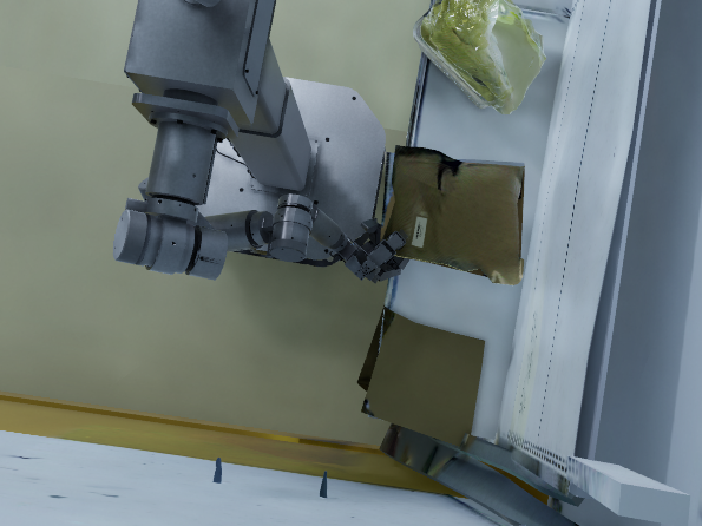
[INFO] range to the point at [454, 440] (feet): 7
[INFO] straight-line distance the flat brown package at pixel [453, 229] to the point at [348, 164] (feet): 3
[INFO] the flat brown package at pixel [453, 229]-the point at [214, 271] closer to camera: point at [214, 271]
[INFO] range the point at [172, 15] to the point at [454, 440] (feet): 3
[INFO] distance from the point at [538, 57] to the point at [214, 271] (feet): 3
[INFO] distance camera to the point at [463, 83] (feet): 7
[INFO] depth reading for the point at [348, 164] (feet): 9
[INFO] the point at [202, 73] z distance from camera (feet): 5
